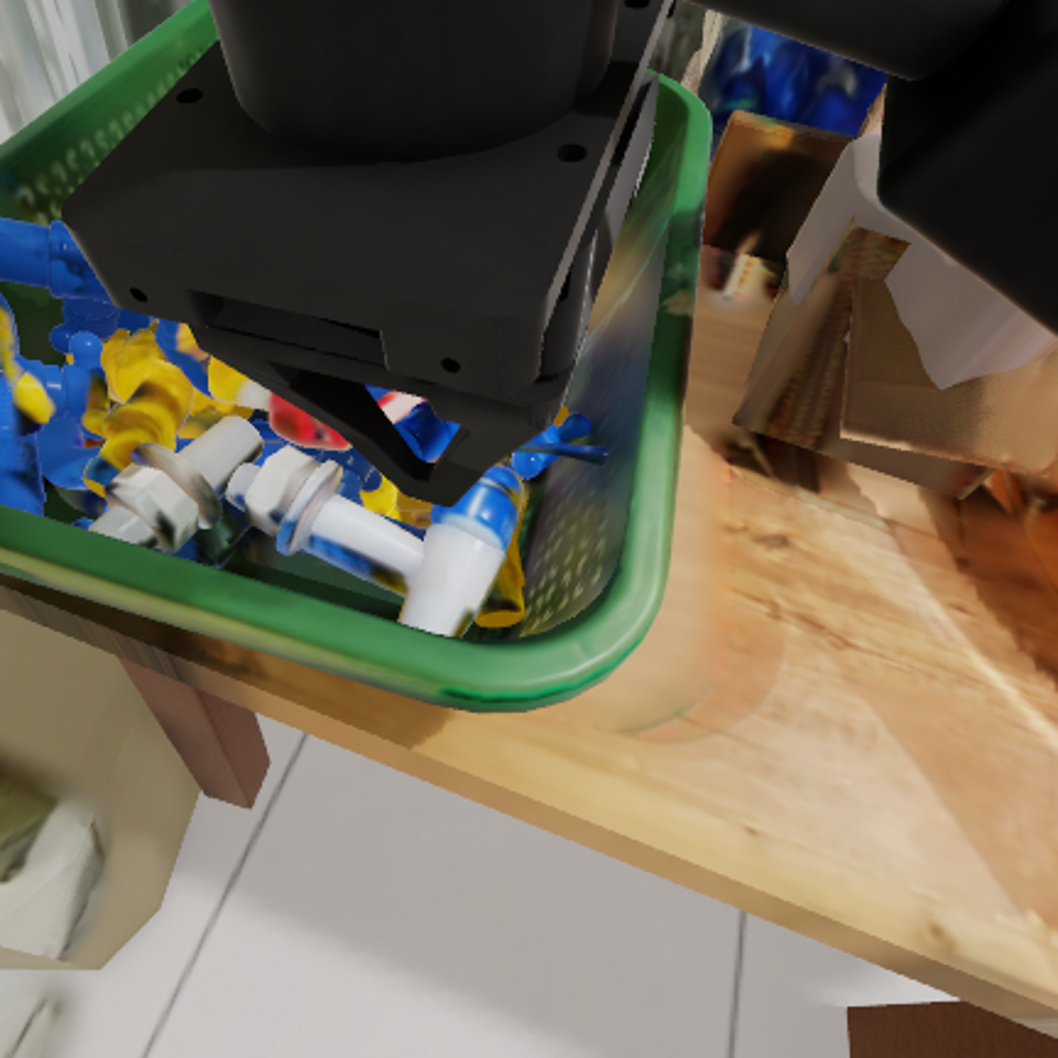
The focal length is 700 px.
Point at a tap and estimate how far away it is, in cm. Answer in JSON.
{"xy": [468, 574], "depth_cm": 22.7}
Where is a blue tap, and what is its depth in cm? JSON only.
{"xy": [28, 397], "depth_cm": 24.6}
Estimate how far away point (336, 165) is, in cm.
9.2
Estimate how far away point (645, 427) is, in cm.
22.5
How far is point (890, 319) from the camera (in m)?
0.284
